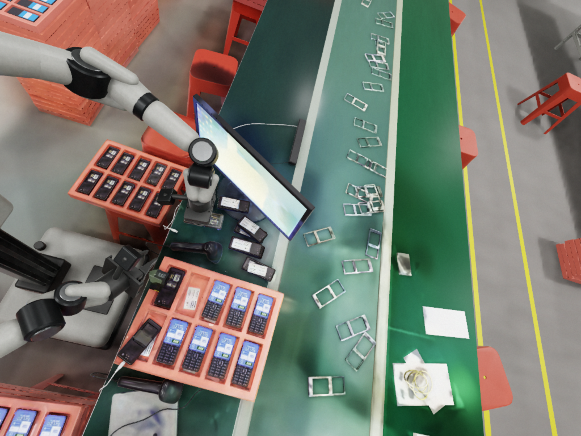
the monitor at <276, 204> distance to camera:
0.94 meters.
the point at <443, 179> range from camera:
1.46 meters.
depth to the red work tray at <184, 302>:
0.88 meters.
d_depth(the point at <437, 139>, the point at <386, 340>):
0.51 meters.
